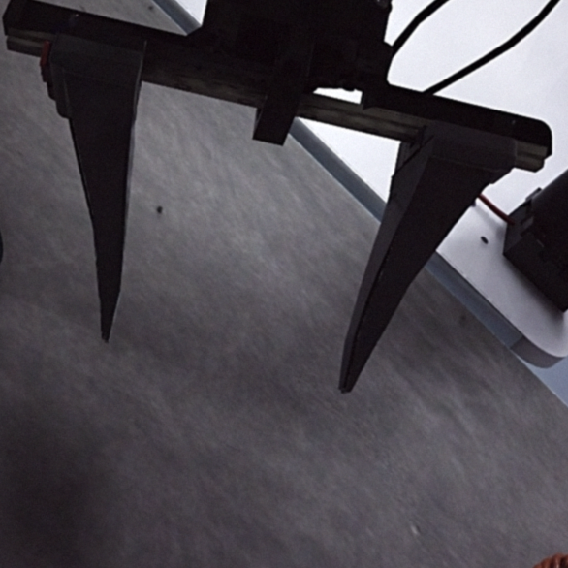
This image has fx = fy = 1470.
the depth at the surface at <53, 458>? I need it in centimetres.
48.1 centimeters.
Find the distance between the surface at <36, 460> and the camera. I need it in centimetres.
47.5 centimeters.
am i right that the surface at <530, 459> is further from camera than the surface at <433, 50>
No.
Give the depth of the surface at <206, 103> relative to the camera. I need it in centimetres.
72.3 centimeters.
